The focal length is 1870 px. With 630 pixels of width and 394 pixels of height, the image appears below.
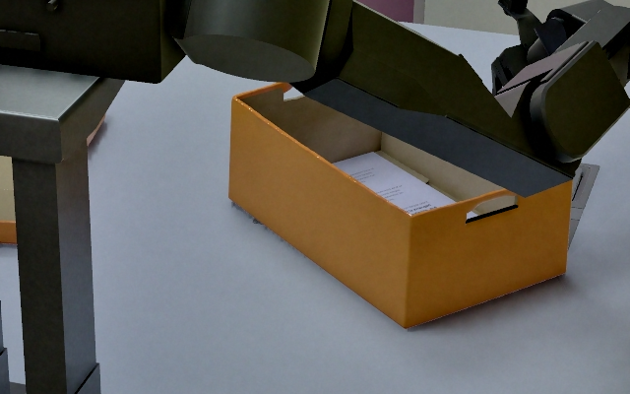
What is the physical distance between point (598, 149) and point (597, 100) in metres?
0.738

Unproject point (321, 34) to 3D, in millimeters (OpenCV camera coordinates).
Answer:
(6, -141, 1629)

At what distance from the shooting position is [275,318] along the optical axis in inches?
85.97

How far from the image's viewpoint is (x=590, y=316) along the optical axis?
220.1 centimetres

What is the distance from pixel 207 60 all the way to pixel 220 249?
701mm

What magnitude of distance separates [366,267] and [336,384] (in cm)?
19.1

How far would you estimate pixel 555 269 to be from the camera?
2270mm

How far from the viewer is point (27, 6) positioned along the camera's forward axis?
1.634m

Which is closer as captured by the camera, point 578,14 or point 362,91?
point 362,91

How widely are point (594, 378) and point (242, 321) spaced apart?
0.409 m

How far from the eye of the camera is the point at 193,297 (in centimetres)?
222.4

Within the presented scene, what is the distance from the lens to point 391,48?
1697 millimetres

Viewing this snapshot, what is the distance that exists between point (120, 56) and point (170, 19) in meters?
0.056

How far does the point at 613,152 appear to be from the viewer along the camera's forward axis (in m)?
2.611

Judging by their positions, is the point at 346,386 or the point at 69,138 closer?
the point at 69,138

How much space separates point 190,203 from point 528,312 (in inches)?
19.47

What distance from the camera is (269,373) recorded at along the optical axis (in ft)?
6.809

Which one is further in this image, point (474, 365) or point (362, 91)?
point (474, 365)

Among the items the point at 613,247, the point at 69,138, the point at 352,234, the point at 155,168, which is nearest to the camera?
the point at 69,138

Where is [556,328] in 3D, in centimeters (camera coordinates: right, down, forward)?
(28.0, 15.2, 217.5)

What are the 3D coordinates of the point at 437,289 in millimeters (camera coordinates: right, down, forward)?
(142, 106, 2165)

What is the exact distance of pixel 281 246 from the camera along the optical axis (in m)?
2.343

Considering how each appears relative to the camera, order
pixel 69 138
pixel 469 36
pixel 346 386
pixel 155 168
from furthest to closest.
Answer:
pixel 469 36 > pixel 155 168 > pixel 346 386 > pixel 69 138
